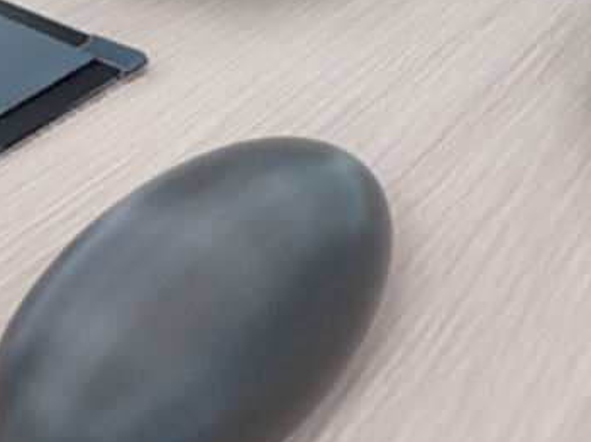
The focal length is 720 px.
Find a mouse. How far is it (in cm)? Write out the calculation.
Location: (273, 303)
Edges: (81, 232), (287, 438)
Apparent span = sqrt((287 - 81)^2 + (438 - 232)^2) = 291 px
Actual span: about 5.5 cm
Distance = focal length * actual span / apparent span = 720 * 5.5 / 291 = 13.6 cm
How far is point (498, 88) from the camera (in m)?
0.231
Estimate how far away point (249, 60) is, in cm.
24.1
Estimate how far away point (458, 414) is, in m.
0.146
